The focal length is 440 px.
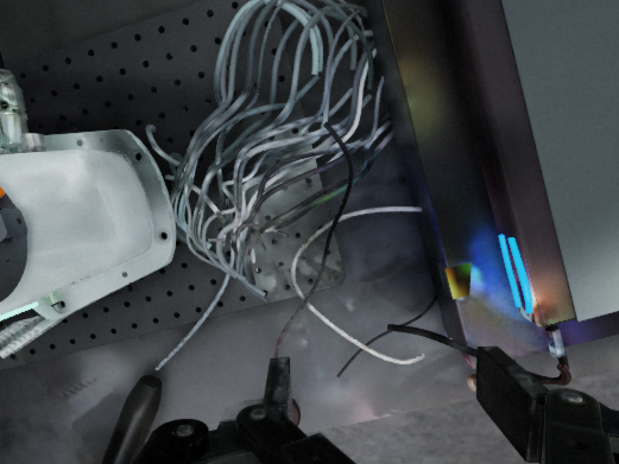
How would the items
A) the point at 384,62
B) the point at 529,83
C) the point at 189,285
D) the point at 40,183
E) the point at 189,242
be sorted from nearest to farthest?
the point at 529,83 < the point at 40,183 < the point at 384,62 < the point at 189,242 < the point at 189,285

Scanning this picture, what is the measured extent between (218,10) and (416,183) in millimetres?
253

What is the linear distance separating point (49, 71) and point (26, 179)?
16.4cm

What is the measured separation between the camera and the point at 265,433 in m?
0.103

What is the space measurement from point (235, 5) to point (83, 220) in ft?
0.835

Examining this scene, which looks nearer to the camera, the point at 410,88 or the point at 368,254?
the point at 410,88

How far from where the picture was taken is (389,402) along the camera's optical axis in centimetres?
49.4

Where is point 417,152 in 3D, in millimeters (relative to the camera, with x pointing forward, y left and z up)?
(378, -90, 65)

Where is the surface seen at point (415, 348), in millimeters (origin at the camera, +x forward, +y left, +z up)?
(486, -117, -130)

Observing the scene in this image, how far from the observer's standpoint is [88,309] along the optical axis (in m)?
0.480

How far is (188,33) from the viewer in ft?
1.466

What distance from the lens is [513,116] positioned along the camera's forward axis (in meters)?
0.329

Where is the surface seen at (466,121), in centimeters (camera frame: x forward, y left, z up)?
(37.1, -12.6, 8.8)

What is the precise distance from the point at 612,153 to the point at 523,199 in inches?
2.59

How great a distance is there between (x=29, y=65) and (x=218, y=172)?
223 millimetres

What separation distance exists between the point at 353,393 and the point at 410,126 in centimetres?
29.7

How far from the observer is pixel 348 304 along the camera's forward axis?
0.484m

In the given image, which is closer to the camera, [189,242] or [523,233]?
[523,233]

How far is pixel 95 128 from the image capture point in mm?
459

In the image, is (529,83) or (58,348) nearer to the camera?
(529,83)

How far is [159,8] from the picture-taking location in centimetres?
46.1

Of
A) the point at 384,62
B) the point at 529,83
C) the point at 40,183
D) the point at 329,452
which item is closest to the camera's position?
the point at 329,452

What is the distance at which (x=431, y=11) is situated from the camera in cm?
36.4
